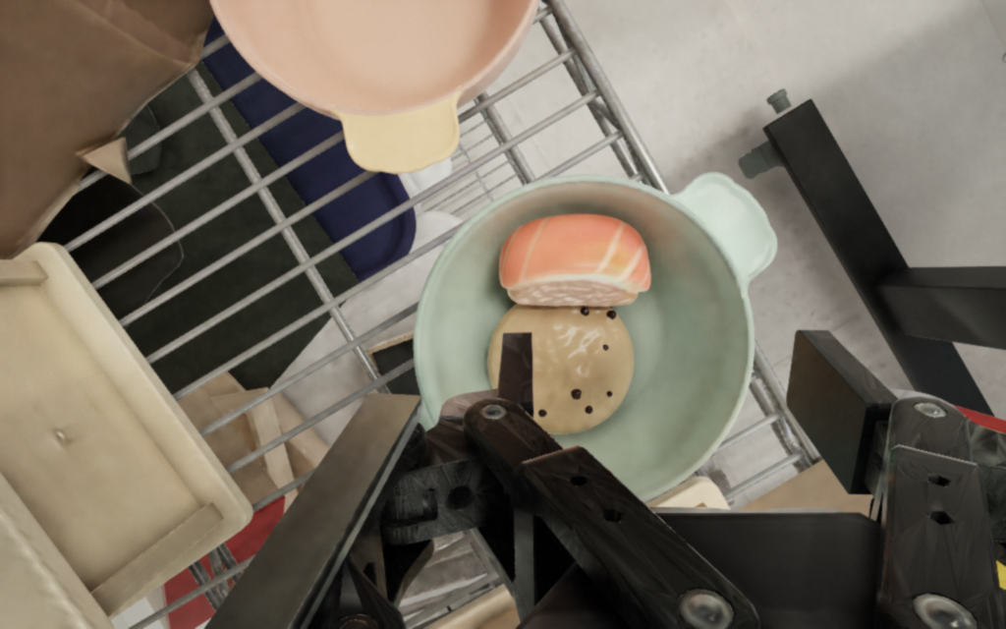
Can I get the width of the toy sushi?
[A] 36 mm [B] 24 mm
[A]
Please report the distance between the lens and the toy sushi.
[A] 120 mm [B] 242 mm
[B]
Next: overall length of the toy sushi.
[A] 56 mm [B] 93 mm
[A]
